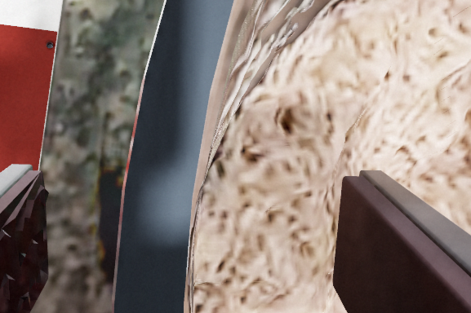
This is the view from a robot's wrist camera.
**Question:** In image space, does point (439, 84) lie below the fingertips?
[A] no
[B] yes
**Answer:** [A]

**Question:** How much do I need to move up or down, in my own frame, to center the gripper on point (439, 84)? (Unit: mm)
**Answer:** 15 mm up

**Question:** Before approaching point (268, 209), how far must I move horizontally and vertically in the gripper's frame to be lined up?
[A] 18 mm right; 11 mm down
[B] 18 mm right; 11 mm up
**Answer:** [A]

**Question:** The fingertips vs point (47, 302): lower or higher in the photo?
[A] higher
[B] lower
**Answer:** [A]

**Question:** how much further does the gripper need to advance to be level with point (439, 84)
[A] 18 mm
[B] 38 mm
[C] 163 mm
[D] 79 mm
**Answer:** [D]

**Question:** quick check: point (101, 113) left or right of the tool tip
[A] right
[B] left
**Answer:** [B]

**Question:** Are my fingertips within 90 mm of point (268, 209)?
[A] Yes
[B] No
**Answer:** [A]

